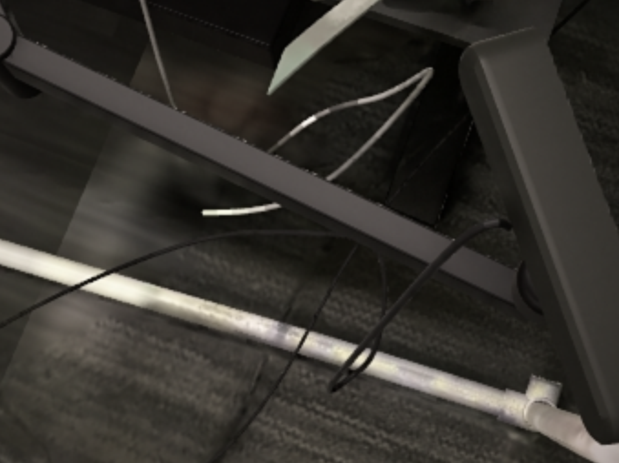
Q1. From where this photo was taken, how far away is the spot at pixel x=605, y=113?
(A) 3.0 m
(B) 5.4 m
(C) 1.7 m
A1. (C)

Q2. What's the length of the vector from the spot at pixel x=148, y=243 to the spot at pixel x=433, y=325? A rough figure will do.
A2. 0.4 m.

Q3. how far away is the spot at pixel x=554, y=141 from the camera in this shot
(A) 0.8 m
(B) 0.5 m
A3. (B)

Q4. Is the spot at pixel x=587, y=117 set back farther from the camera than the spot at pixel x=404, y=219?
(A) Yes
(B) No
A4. (A)

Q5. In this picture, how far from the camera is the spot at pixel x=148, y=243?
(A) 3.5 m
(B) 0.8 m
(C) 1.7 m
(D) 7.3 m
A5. (C)

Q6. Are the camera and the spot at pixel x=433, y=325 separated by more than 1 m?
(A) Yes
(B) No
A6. (A)

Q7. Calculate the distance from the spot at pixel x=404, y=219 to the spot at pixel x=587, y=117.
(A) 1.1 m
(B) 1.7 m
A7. (A)

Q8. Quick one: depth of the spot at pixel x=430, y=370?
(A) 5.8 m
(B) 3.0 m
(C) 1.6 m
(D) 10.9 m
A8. (C)

